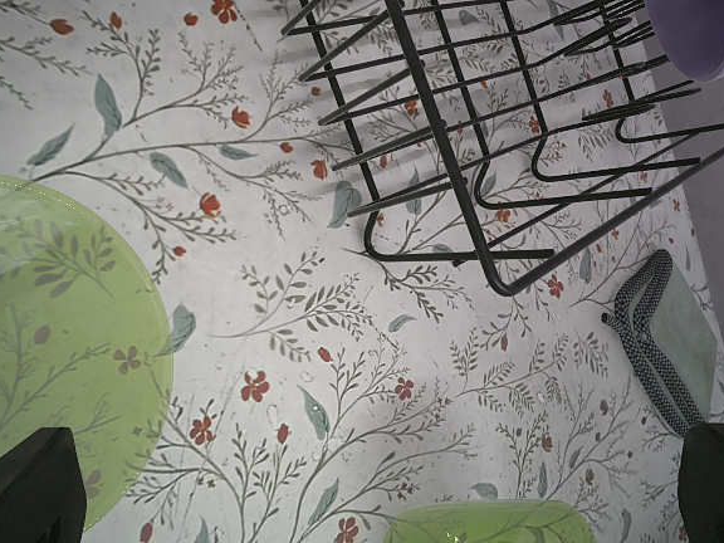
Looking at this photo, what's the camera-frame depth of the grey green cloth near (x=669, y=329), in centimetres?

61 centimetres

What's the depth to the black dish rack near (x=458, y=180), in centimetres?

29 centimetres

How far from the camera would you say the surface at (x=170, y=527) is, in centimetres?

31 centimetres

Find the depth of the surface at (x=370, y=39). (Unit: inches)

17 inches

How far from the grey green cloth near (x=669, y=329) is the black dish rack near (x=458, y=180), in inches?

16 inches

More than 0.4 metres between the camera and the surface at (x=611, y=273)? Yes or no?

Yes

